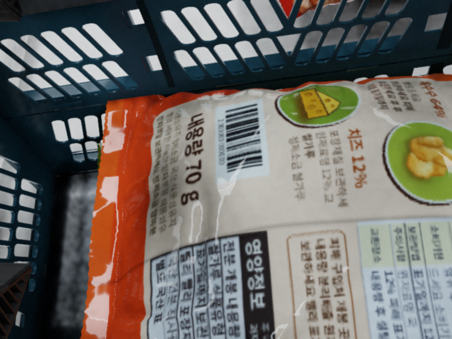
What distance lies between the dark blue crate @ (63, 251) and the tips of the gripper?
The dark blue crate @ (63, 251) is located 120 millimeters from the end effector's fingertips.
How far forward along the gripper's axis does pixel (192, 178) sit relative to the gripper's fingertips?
The along-axis distance from the fingertips to pixel (192, 178) works out to 8 millimeters.
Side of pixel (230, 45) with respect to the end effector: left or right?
Measured against the claw, pixel (230, 45) lies right.
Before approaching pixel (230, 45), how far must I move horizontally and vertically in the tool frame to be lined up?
Aligning the claw with pixel (230, 45) in the gripper frame takes 77 millimeters right and 41 millimeters up.
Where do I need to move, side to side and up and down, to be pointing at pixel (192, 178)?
Lining up the fingers on pixel (192, 178) means moving them 65 millimeters right and 13 millimeters down.
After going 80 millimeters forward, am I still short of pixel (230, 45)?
no
